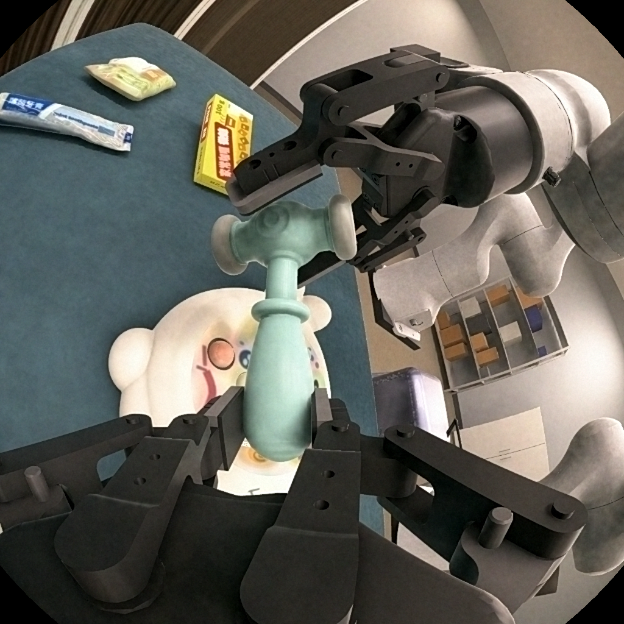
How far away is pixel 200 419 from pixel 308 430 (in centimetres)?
4.3

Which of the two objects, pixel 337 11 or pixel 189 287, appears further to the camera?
pixel 337 11

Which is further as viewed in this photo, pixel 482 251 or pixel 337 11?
pixel 337 11

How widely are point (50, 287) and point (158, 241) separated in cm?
11.7

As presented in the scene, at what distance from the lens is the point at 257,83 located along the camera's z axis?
1.08m

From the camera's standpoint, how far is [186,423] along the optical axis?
0.07 metres

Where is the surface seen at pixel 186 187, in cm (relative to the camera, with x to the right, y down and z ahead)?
(-15.2, -15.1, 28.8)

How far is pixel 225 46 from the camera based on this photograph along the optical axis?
2.518 ft

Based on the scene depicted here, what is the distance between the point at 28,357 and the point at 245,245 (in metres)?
0.18

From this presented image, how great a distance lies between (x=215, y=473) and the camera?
7.5 cm

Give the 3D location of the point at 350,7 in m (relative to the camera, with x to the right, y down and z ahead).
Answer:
(0.177, -1.418, 0.714)

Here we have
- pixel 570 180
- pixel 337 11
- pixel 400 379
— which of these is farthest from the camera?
pixel 337 11

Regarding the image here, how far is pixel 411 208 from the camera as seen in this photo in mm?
143

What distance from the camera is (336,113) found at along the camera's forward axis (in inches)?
3.09

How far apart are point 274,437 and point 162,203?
0.27 metres

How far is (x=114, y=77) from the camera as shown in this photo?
19.8 cm

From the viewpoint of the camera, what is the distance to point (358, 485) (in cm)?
4.1
